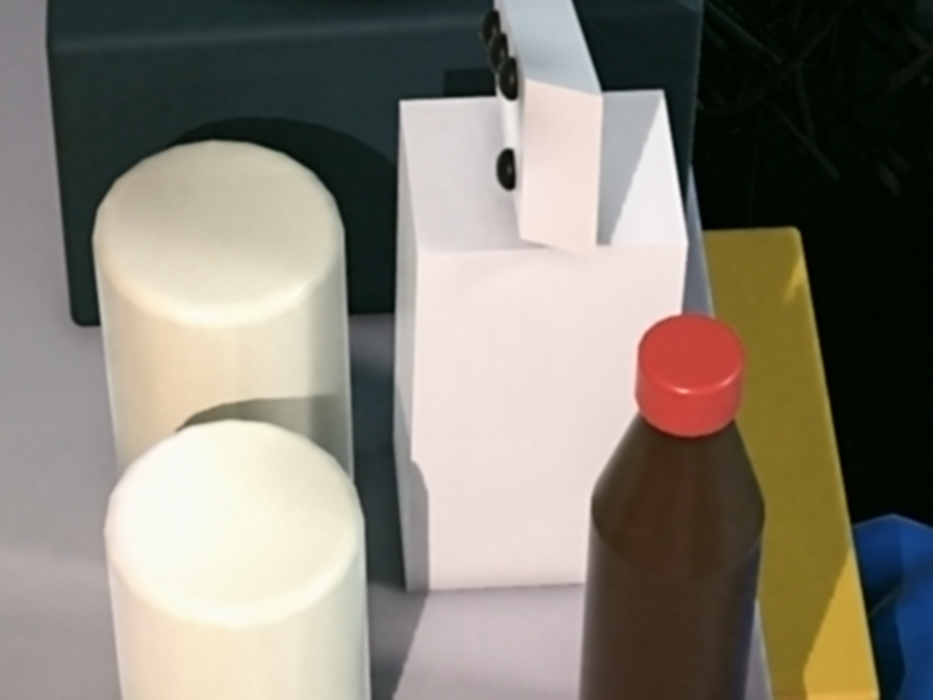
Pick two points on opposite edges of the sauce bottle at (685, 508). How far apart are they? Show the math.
True span: about 5.9 cm
Edge pixels: (590, 503), (765, 514)
Apparent span = sqrt((765 - 590)^2 + (514 - 503)^2) = 175 px
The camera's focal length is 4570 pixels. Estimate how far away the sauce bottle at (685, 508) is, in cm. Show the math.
Depth = focal length * true span / apparent span = 4570 * 5.9 / 175 = 154.1 cm
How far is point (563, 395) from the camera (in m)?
1.66
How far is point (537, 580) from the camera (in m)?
1.73
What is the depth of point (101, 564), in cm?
174.2
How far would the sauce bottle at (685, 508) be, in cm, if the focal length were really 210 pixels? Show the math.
Depth = focal length * true span / apparent span = 210 * 5.9 / 175 = 7.1 cm
